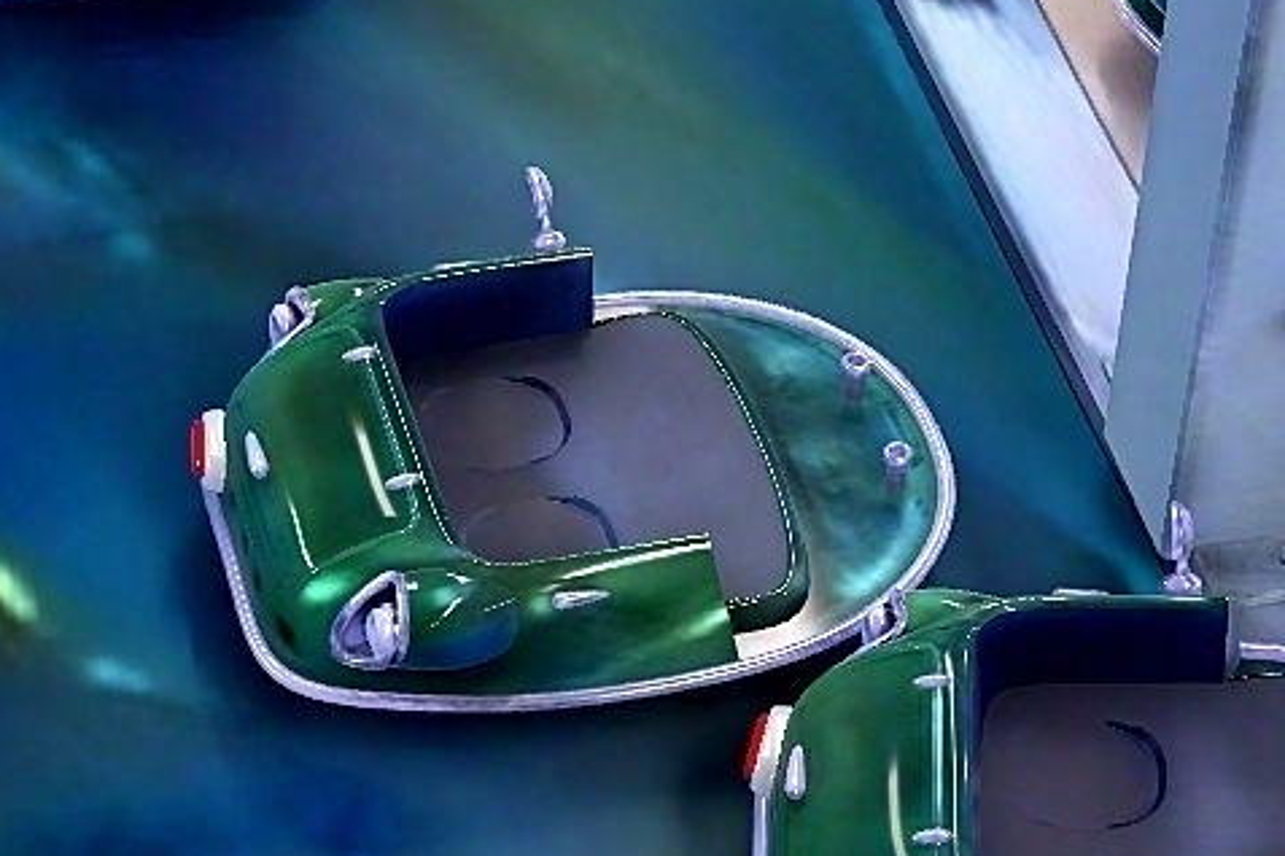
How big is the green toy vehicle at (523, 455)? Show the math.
Physical size ≈ 17.4 cm
Opposite edges: (218, 548), (875, 350)
Apparent size = √((875 − 218)² + (548 − 350)²) = 686 px
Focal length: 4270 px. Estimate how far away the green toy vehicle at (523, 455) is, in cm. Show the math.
Distance from the camera = focal length × physical size ÷ apparent size = 4270 × 17.4 ÷ 686 = 108.3 cm
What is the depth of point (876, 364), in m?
1.078
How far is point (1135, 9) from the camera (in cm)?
116.4
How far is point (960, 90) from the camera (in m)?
1.188
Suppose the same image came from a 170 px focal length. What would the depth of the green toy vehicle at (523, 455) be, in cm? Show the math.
Distance from the camera = focal length × physical size ÷ apparent size = 170 × 17.4 ÷ 686 = 4.3 cm
